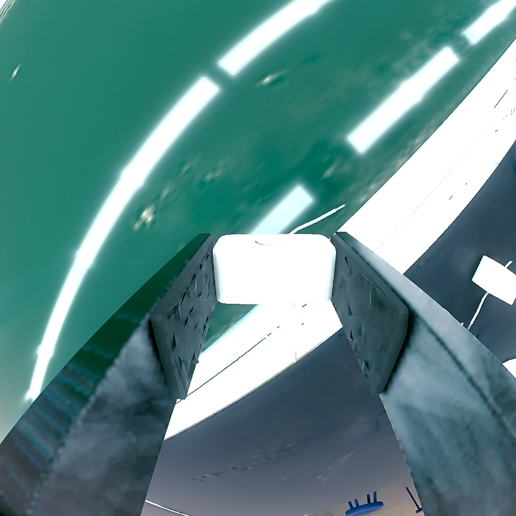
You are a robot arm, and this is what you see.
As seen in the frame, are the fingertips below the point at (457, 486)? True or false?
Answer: False.
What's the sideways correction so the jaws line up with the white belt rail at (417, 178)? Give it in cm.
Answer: Right 7.2 cm.
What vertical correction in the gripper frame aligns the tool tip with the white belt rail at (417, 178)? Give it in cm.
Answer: Up 3.4 cm.
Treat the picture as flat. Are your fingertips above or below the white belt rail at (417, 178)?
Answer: Below.
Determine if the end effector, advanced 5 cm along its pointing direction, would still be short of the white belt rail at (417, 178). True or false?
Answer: False.
